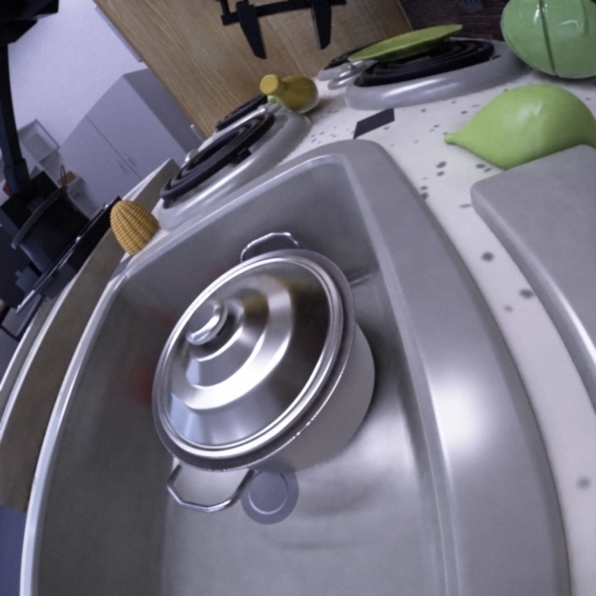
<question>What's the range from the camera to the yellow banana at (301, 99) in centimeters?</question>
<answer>18.9 cm</answer>
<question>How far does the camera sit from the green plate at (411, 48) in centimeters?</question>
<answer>14.1 cm</answer>
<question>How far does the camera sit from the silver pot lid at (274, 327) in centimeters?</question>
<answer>9.7 cm</answer>
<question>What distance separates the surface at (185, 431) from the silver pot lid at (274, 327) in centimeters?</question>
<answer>4.9 cm</answer>
